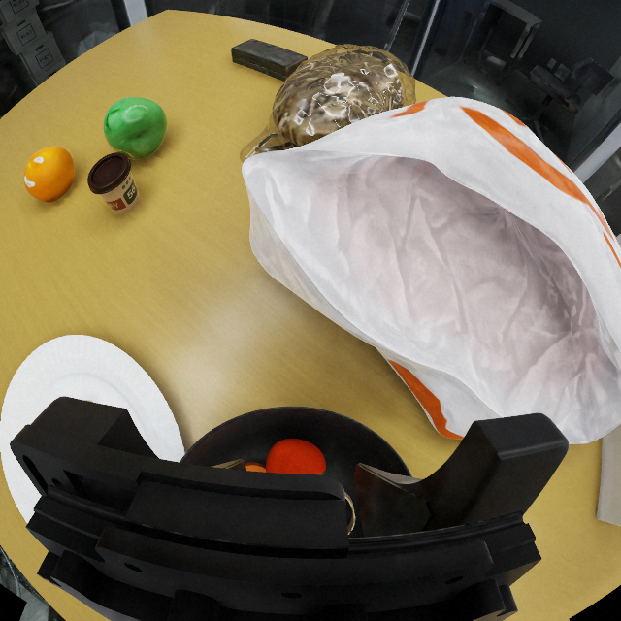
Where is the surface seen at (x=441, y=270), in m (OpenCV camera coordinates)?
(0.122, -0.038, 0.277)

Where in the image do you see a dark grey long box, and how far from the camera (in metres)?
[247,50], 0.380 metres

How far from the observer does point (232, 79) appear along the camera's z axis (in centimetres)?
39.2

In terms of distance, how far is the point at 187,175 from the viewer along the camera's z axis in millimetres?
324

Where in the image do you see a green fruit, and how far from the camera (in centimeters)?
[127, 133], 27.6 centimeters

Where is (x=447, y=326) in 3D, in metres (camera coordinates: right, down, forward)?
(0.119, 0.014, 0.257)

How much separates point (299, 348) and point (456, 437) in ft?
0.519

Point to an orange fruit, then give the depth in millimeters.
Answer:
(50, 177), 269 millimeters

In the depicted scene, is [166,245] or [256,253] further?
[166,245]

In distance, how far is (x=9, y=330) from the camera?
250mm

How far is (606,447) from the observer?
0.789ft

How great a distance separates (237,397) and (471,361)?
20.0cm

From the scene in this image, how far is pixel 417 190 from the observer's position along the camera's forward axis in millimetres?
285

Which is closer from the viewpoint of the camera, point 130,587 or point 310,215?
point 130,587

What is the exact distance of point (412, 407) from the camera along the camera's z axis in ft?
0.857

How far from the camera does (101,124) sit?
1.158 feet

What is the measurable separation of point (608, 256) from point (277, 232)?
256 mm

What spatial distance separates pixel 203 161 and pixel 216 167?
0.071 feet

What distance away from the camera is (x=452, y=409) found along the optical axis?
0.221 m
